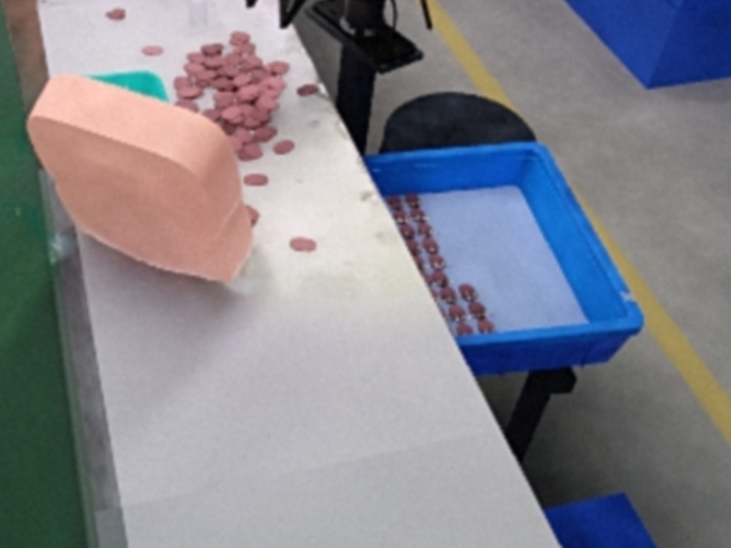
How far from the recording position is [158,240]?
101.9cm

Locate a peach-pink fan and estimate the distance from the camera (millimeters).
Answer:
[153,165], 913 millimeters

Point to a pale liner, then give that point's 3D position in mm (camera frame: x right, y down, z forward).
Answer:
[531,276], at (255, 4, 1469)

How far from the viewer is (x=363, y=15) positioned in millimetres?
1445

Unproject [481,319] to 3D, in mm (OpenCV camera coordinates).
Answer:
(169, 69, 1390)

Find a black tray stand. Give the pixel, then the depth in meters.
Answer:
[527,404], 1.450 meters

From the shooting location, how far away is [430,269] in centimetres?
145.7

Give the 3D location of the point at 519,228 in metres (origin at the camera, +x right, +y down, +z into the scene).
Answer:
(0.249, -0.075, 1.544)

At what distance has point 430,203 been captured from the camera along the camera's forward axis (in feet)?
5.13

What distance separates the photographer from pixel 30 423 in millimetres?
925

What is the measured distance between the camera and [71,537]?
84.3 centimetres

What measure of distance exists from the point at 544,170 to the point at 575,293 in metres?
0.22

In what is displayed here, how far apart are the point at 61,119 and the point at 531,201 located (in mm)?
885

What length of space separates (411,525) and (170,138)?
1.490ft

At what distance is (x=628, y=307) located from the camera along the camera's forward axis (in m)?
1.33

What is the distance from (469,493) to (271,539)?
20.7cm

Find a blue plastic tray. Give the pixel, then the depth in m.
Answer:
(433, 170), 1.545 m

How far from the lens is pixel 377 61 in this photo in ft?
4.71
